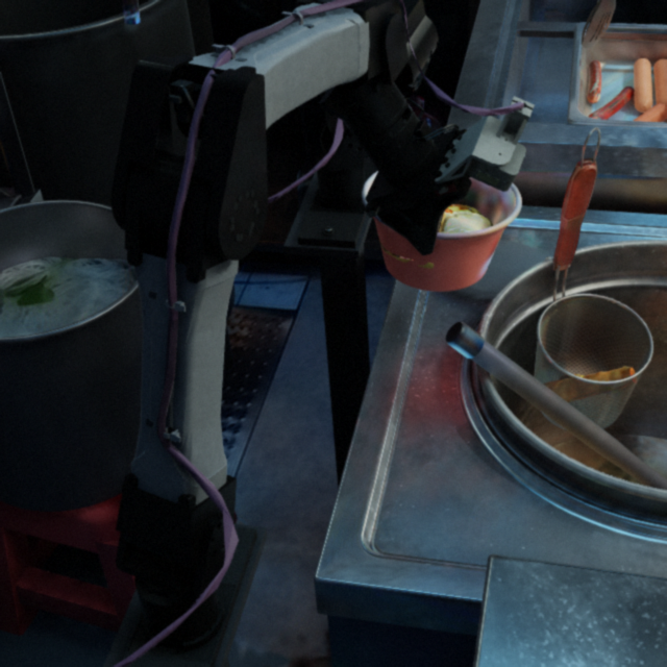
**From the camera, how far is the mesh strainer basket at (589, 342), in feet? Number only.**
4

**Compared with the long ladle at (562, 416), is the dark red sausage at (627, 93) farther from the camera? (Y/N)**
Y

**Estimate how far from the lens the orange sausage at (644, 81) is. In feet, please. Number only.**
5

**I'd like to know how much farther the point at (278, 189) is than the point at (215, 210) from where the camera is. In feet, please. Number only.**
7

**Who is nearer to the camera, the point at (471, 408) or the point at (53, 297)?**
point at (471, 408)

